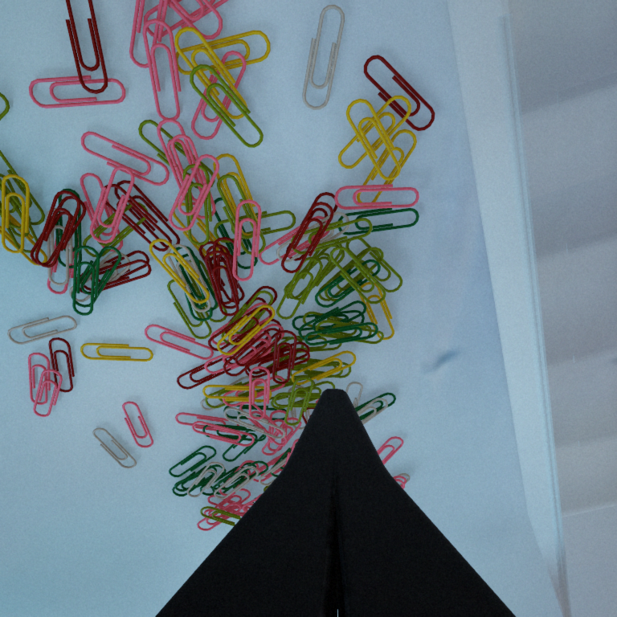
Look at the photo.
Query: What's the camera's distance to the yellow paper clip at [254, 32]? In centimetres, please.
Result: 14.7 cm
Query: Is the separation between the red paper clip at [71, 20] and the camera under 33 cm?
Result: yes
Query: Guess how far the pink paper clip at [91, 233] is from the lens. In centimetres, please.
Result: 17.2 cm
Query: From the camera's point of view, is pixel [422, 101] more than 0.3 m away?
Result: no
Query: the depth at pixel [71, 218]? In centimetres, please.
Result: 16.9 cm
